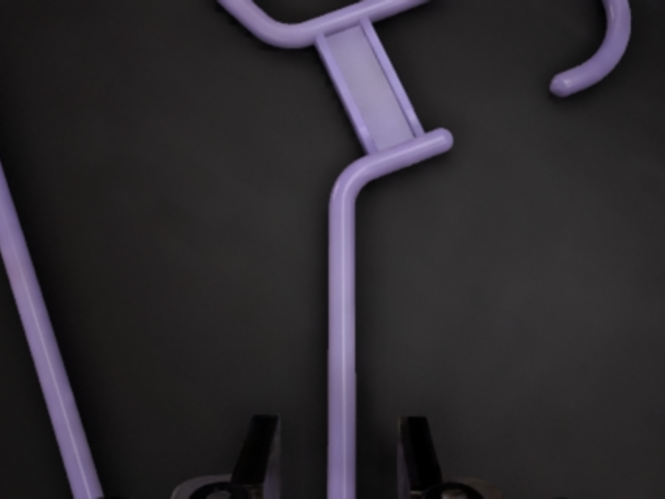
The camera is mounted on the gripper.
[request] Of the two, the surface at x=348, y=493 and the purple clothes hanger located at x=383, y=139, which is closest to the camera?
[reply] surface at x=348, y=493
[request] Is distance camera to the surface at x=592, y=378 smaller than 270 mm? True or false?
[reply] True.
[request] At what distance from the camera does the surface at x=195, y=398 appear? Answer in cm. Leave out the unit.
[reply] 20.3
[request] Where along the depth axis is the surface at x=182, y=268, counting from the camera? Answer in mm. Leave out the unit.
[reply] 213
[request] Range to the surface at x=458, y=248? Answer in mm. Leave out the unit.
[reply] 213
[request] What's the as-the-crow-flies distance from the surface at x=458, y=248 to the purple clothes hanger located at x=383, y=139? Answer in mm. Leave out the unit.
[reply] 39
